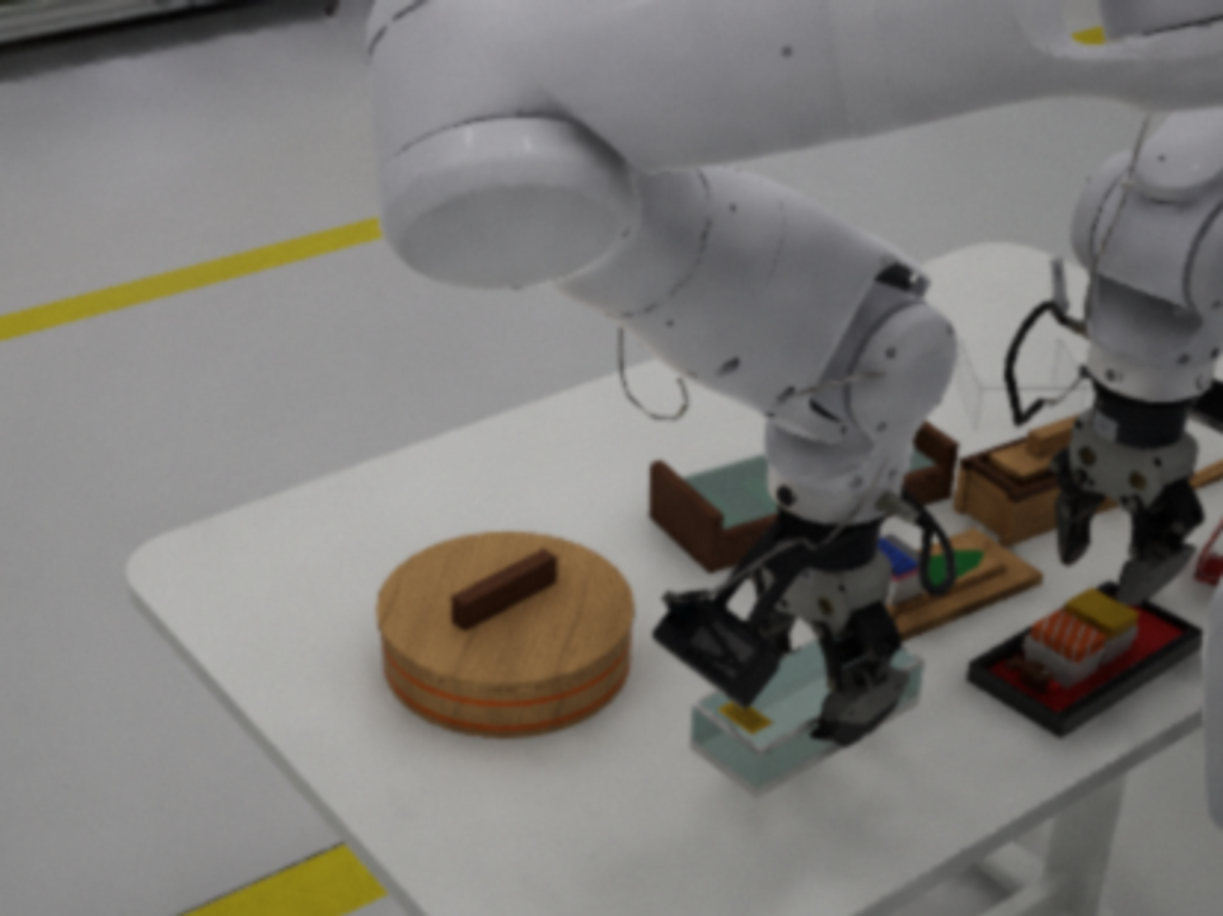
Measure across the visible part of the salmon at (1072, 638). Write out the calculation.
Real span ≈ 4.1 cm
Edge pixels: (1040, 620), (1097, 652)
Span in the image = √((1097 - 1040)² + (652 - 620)²) = 65 px
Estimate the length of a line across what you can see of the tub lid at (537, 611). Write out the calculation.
Real span ≈ 17.6 cm
Edge pixels: (375, 611), (634, 611)
Span in the image = 634 - 375 = 259 px
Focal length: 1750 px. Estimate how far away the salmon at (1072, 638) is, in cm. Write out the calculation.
Distance from the camera = focal length × real span / span in the image = 1750 × 4.1 / 65 = 110.4 cm
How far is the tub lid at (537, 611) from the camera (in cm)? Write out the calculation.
Distance from the camera = focal length × real span / span in the image = 1750 × 17.6 / 259 = 118.9 cm
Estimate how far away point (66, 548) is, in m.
2.538
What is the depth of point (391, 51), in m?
0.683
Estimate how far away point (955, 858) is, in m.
1.050
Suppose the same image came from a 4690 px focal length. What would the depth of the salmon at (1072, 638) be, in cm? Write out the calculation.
Distance from the camera = focal length × real span / span in the image = 4690 × 4.1 / 65 = 295.8 cm
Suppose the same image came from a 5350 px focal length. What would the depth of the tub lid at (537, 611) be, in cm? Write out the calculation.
Distance from the camera = focal length × real span / span in the image = 5350 × 17.6 / 259 = 363.6 cm
